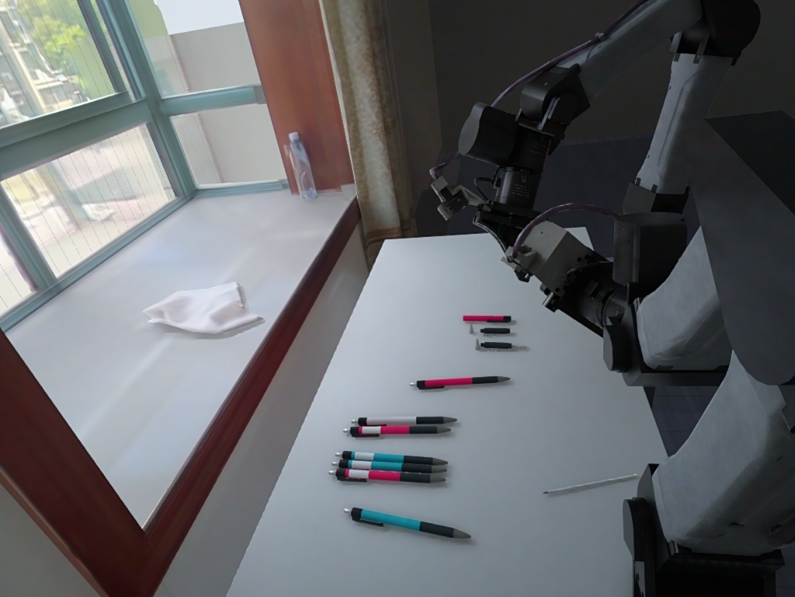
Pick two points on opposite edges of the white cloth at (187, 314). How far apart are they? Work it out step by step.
Actual size: about 22.1 cm
Opposite edges: (148, 321), (244, 305)
Size in pixels = sqrt((244 - 148)^2 + (321 - 305)^2) = 97 px
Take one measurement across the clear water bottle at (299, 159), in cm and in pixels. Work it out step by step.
Actual size: about 23.6 cm
Opposite edges: (292, 132), (309, 198)
Size in pixels = sqrt((309 - 292)^2 + (198 - 132)^2) = 68 px
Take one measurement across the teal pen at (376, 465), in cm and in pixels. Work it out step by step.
Actual size: about 14.2 cm
Opposite edges: (331, 463), (447, 470)
Size in pixels = sqrt((447 - 331)^2 + (470 - 463)^2) = 116 px
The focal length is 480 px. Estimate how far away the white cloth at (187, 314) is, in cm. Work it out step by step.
Depth = focal length * actual size / size in pixels = 480 * 22.1 / 97 = 109.4 cm
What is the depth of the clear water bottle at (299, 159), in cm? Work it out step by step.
Depth = focal length * actual size / size in pixels = 480 * 23.6 / 68 = 166.6 cm
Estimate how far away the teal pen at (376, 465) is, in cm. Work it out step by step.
Depth = focal length * actual size / size in pixels = 480 * 14.2 / 116 = 58.8 cm
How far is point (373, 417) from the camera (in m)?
0.646
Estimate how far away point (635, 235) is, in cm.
41.8
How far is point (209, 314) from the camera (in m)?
1.145
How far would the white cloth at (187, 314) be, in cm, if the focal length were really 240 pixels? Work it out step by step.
Depth = focal length * actual size / size in pixels = 240 * 22.1 / 97 = 54.7 cm
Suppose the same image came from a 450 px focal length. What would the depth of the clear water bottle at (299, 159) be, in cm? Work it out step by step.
Depth = focal length * actual size / size in pixels = 450 * 23.6 / 68 = 156.2 cm
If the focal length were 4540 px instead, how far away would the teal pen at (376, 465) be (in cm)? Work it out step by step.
Depth = focal length * actual size / size in pixels = 4540 * 14.2 / 116 = 555.8 cm
